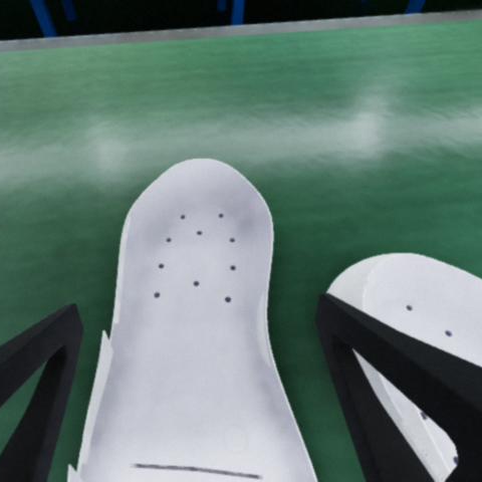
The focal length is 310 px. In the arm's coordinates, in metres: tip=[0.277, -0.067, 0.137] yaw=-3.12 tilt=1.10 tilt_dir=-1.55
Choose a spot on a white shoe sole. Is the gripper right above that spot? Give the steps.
White shoe sole: at (210, 300)
Where the gripper would land: (200, 342)
Gap right in the image ≈ 0.006 m
Gap up in the image ≈ 0.022 m
Image right, in the arm's axes = (cos(yaw), sin(yaw)) = (cos(-3.12), sin(-3.12)) = (-1.000, -0.022)
Image up, in the arm's axes = (-sin(yaw), cos(yaw)) = (0.022, -1.000)
Move = gap right × image right + gap up × image up = 0.006 × (-1.000, -0.022) + 0.022 × (0.022, -1.000) = (-0.006, -0.022) m
Target = tip + move = (0.277, -0.067) + (-0.006, -0.022) = (0.271, -0.089) m
Distance to move = √((-0.006)² + (-0.022)²) = 0.023 m
Lined up (within 0.02 m)? 0.023 ≥ 0.02, so no
